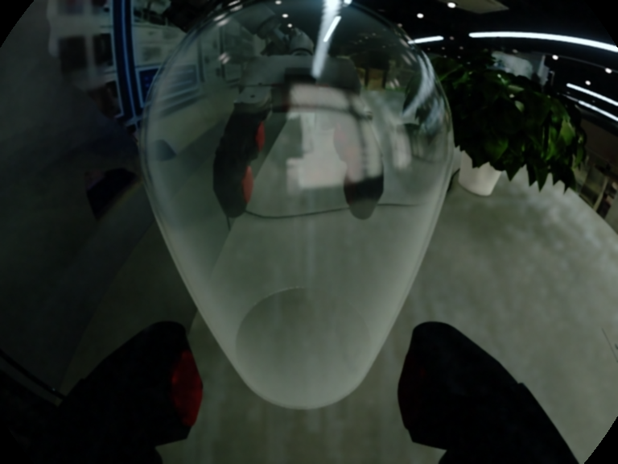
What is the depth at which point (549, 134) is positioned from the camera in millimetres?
243

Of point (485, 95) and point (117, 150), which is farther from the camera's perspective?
point (117, 150)

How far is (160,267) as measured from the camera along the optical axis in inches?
51.91

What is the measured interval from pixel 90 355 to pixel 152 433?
1382mm

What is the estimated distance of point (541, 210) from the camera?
469 millimetres

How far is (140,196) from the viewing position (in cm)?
151.4

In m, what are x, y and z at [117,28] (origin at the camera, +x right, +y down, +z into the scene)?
(-1.236, -1.309, 0.854)

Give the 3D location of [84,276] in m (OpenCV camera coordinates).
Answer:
(-1.241, 0.246, 0.952)

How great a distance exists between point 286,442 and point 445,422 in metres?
0.158

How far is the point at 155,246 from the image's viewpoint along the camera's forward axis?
1476 millimetres

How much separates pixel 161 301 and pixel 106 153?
0.963 metres

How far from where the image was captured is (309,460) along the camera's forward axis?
146 mm

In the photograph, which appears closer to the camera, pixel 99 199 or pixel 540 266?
pixel 540 266

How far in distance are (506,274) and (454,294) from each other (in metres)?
0.125

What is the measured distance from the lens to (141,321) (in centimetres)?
101.3

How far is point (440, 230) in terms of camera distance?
0.396 m

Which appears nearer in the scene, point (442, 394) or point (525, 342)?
point (442, 394)
